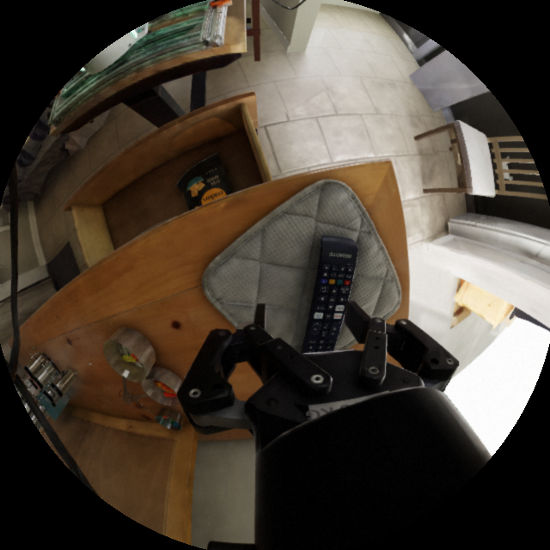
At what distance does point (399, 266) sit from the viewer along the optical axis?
233mm

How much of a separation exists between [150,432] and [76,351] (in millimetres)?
262

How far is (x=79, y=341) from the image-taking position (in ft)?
0.81

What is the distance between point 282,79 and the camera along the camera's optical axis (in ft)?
2.49

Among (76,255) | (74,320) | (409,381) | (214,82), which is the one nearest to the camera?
(409,381)

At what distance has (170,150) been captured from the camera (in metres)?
0.34

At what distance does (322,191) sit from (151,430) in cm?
60.3

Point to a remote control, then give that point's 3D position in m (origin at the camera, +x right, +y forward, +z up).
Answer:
(335, 261), at (0.062, 0.193, 0.014)

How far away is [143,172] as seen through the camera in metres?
0.38

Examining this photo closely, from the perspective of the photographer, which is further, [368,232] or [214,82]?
[214,82]

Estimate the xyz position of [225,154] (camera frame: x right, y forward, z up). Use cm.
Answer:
(-11.8, 39.3, 28.7)

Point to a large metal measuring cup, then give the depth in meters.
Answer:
[139,344], 0.224 meters

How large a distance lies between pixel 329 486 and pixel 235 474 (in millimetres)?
511

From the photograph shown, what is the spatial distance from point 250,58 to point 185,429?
177.3cm

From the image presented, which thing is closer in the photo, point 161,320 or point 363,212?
point 363,212

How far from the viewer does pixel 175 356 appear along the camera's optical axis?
25.7 cm

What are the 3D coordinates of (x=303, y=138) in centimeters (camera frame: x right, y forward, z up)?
(16.2, 90.5, 76.6)

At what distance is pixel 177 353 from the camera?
0.26 m

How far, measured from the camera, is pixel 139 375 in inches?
9.32
